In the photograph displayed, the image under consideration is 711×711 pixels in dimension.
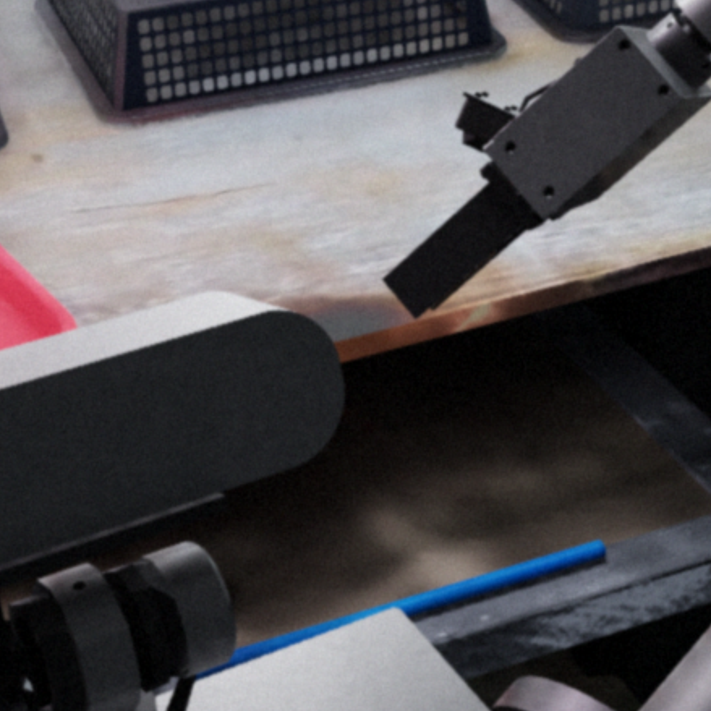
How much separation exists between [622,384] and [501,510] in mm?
209

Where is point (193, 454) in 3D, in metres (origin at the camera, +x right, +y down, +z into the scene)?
(-0.041, 0.025, 0.484)

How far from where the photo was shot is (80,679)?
1.585 feet

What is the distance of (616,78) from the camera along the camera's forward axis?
0.850 meters

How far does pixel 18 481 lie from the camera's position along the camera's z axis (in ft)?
1.524

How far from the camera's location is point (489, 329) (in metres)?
1.774

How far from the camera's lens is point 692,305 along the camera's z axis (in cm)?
173.6

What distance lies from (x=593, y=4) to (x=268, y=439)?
1.374m

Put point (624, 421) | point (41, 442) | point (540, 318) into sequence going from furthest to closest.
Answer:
point (540, 318) → point (624, 421) → point (41, 442)

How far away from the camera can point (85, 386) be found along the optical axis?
0.468 metres

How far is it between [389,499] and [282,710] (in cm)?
91.8

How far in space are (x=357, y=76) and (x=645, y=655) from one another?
670 millimetres

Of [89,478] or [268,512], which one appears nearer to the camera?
[89,478]

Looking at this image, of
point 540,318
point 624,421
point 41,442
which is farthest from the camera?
point 540,318

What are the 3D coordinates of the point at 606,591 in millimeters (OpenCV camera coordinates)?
(190, 178, 1451)

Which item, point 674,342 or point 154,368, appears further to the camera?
point 674,342

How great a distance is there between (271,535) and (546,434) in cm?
26.6

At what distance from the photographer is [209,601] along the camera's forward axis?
0.498 metres

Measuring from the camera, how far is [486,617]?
1426mm

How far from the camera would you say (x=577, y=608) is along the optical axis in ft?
4.743

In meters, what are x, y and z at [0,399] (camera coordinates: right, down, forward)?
(-0.085, 0.010, 0.459)

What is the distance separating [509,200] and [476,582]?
58.7cm

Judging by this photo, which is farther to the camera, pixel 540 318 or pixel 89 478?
pixel 540 318
